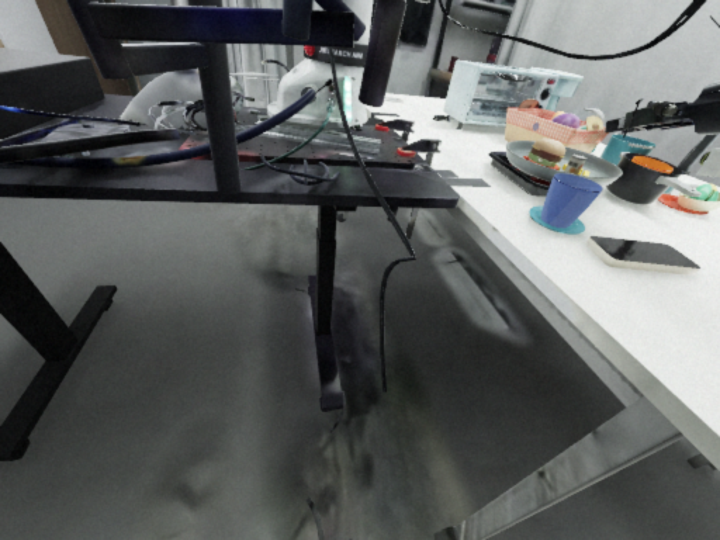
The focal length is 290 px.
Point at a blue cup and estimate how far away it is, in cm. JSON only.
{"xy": [561, 207], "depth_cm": 51.5}
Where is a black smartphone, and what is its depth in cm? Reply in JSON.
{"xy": [637, 258], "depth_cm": 46.3}
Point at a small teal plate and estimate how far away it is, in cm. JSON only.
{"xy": [571, 229], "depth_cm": 54.1}
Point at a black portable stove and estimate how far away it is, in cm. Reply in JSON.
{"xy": [499, 163], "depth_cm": 76.0}
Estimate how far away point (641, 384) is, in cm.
31.8
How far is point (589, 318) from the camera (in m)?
0.368
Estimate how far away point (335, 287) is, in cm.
144.5
